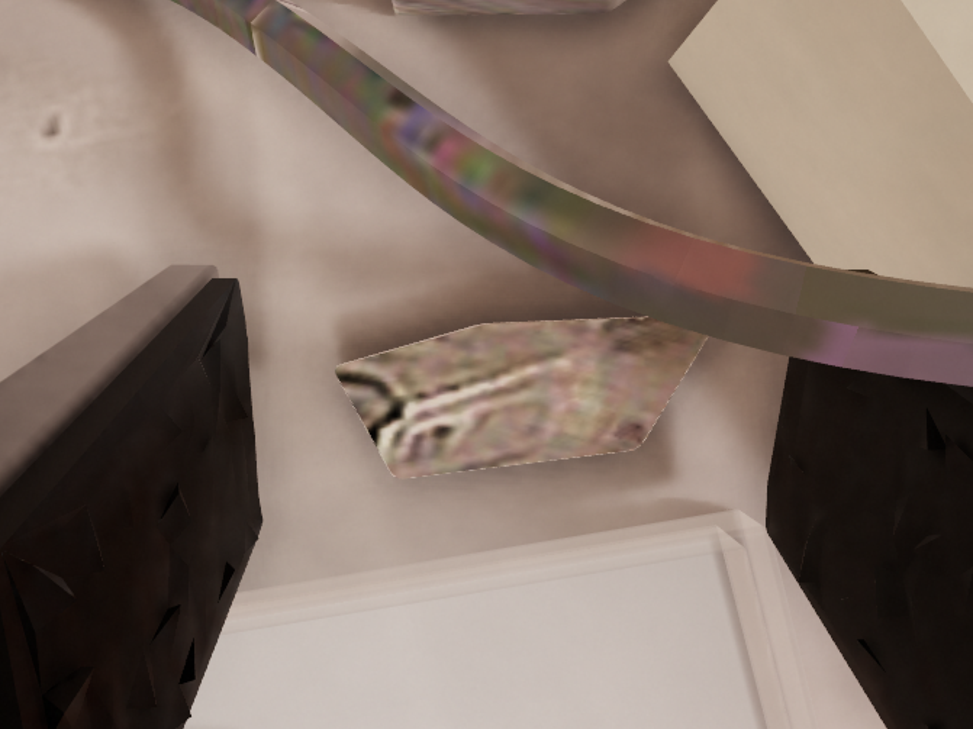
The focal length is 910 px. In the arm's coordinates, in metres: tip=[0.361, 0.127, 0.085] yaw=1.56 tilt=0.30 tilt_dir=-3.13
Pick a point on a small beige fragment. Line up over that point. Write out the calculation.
Small beige fragment: pixel (470, 380)
Going straight down, the gripper lands at: (510, 397)
Offset right in the image ≈ -0.004 m
Offset up in the image ≈ 0.001 m
Image right, in the arm's axes = (cos(yaw), sin(yaw)) = (cos(1.56), sin(1.56)) = (0.011, 1.000)
Image up, in the arm's axes = (-sin(yaw), cos(yaw)) = (-1.000, 0.011)
Move = offset right * image right + offset up * image up = -0.004 * (0.011, 1.000) + 0.001 * (-1.000, 0.011) = (-0.001, -0.004) m
Target = tip + move = (0.361, 0.127) + (-0.001, -0.004) = (0.360, 0.123) m
Distance to move = sqrt((-0.001)^2 + (-0.004)^2) = 0.004 m
Lined up before the move (within 0.02 m)? 0.004 < 0.02, so yes
